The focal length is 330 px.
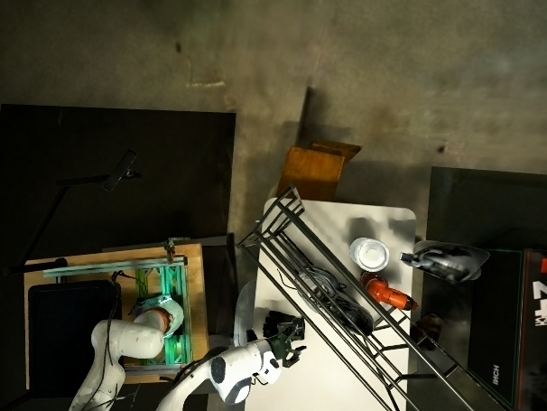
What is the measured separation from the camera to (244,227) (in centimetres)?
227.8

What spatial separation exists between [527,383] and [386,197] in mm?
1153

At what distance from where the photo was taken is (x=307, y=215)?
1.373m

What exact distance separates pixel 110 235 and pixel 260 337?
1.556 metres

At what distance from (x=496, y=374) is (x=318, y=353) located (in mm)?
1074

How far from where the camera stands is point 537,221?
2.039m

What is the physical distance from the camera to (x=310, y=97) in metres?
2.288

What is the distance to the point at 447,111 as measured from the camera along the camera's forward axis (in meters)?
2.167

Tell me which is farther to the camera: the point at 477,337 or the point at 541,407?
the point at 477,337

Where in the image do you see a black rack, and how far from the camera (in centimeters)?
(288,266), 72.5 centimeters

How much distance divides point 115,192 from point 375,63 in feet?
6.685

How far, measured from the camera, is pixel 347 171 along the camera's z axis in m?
2.218

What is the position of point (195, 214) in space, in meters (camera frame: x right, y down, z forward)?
(-0.546, 0.062, 2.317)

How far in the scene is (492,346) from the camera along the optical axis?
178.2 cm

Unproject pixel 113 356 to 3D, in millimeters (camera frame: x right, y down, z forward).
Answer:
(-529, 497, 1095)

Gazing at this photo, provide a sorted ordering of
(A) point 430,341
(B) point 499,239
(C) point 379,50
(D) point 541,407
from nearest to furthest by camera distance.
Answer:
(D) point 541,407 < (A) point 430,341 < (B) point 499,239 < (C) point 379,50

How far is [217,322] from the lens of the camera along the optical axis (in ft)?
7.387

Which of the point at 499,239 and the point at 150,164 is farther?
the point at 150,164
